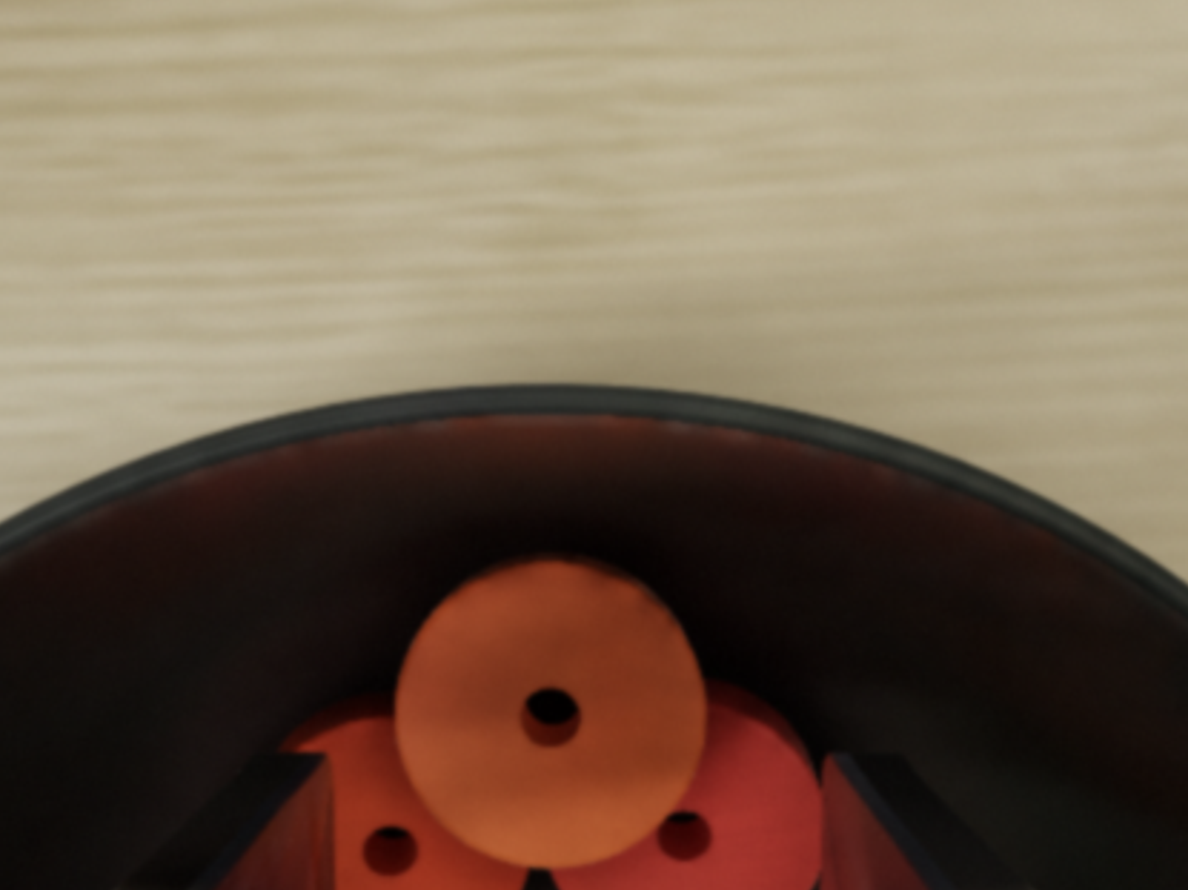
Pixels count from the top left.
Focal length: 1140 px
Width-wise, the orange ring at (528, 808) comes in at thirty-six millimetres.
The distance from the camera to the orange ring at (528, 808) is one hundred thirty-two millimetres.
